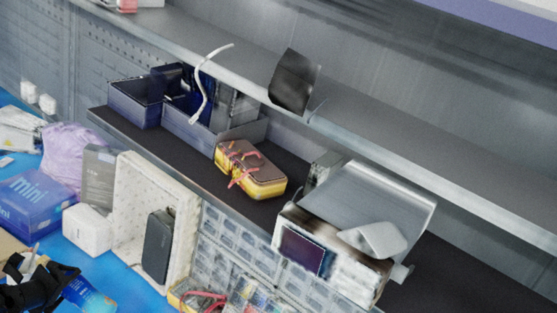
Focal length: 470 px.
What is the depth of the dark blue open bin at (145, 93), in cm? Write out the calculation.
Real size ≈ 13.6 cm
Opposite edges: (142, 74), (151, 127)
Size in pixels = sqrt((151 - 142)^2 + (127 - 74)^2) = 54 px
Depth = focal length * real size / size in pixels = 470 * 13.6 / 54 = 118.4 cm
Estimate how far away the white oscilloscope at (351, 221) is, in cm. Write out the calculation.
Real size ≈ 20.8 cm
Opposite edges: (307, 194), (405, 256)
Size in pixels = sqrt((405 - 307)^2 + (256 - 194)^2) = 116 px
Depth = focal length * real size / size in pixels = 470 * 20.8 / 116 = 84.3 cm
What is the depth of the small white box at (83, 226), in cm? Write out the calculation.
Real size ≈ 17.5 cm
Opposite edges: (62, 210), (110, 246)
Size in pixels = sqrt((110 - 62)^2 + (246 - 210)^2) = 60 px
Depth = focal length * real size / size in pixels = 470 * 17.5 / 60 = 137.1 cm
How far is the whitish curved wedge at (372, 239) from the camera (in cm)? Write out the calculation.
Real size ≈ 5.9 cm
Opposite edges: (368, 224), (377, 258)
Size in pixels = sqrt((377 - 368)^2 + (258 - 224)^2) = 35 px
Depth = focal length * real size / size in pixels = 470 * 5.9 / 35 = 79.2 cm
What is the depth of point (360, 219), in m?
0.850
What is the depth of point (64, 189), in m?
1.425
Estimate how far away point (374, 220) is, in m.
0.853
